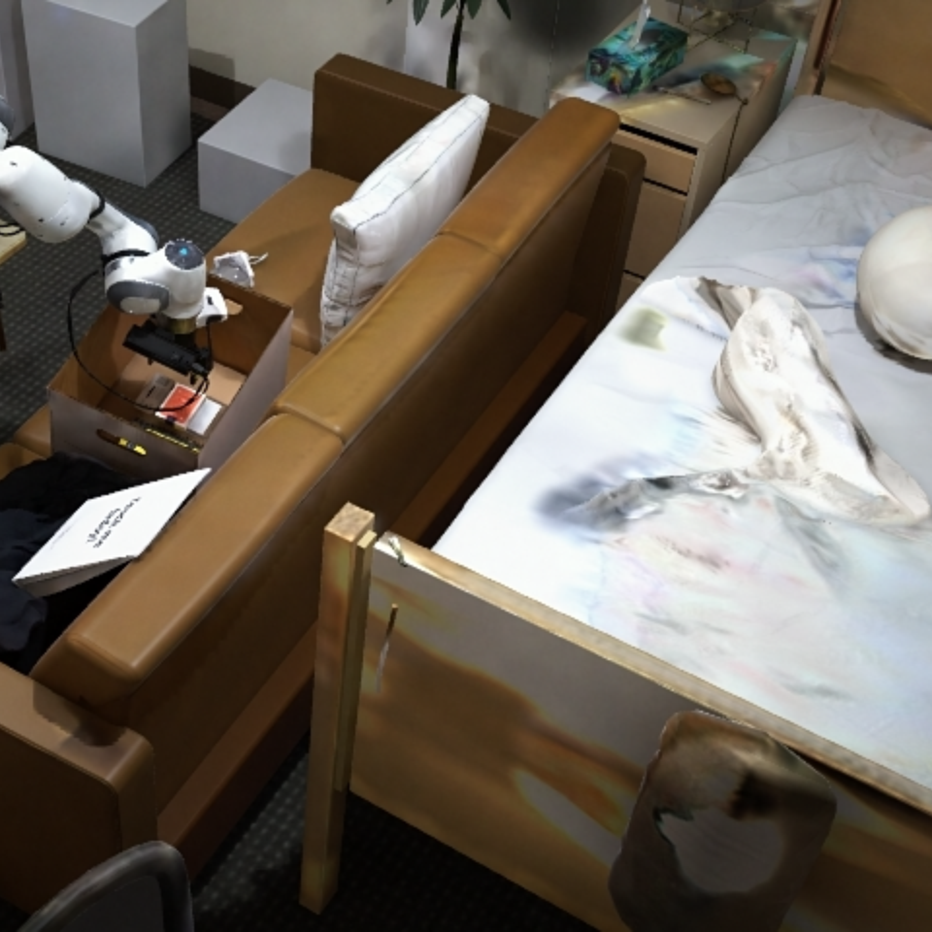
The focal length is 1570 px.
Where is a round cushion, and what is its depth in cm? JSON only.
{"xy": [917, 257], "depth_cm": 285.8}
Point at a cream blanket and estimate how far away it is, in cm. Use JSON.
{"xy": [841, 476], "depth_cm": 268.6}
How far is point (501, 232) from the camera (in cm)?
298.2
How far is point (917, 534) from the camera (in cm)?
265.2
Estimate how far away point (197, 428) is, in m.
3.115
